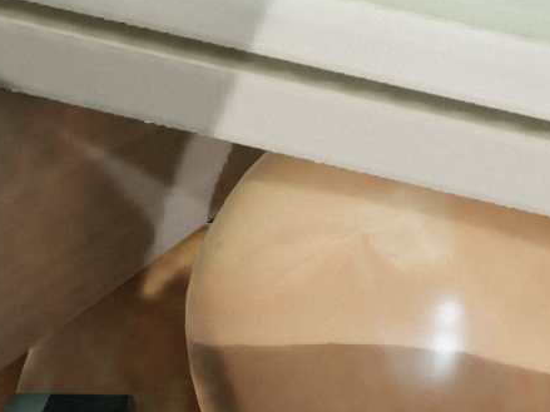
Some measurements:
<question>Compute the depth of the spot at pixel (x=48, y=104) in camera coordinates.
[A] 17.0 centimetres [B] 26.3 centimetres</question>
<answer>A</answer>
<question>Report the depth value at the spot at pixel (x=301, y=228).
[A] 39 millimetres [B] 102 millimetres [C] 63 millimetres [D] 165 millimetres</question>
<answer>D</answer>
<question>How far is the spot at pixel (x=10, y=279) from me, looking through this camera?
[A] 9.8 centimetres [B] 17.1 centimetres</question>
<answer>B</answer>
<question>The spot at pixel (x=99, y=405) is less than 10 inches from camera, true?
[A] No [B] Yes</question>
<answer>B</answer>
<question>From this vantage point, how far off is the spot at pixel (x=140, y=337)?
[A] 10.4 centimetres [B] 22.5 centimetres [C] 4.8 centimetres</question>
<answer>B</answer>
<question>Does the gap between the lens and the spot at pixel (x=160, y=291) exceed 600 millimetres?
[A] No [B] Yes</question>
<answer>A</answer>
